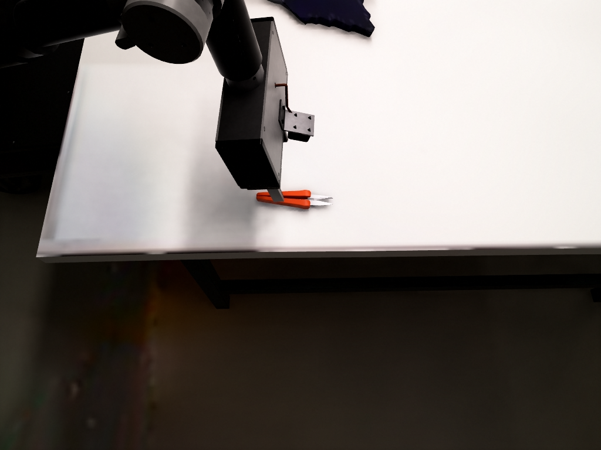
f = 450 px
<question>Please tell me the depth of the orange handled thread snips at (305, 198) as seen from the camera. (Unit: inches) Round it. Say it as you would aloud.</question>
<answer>twenty-four inches</answer>
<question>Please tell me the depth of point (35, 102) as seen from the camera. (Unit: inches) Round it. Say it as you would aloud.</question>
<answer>forty-seven inches</answer>
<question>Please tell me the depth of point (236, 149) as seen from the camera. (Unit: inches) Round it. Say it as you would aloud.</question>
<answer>sixteen inches</answer>
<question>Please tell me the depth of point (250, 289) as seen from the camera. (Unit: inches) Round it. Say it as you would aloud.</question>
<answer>forty-seven inches</answer>
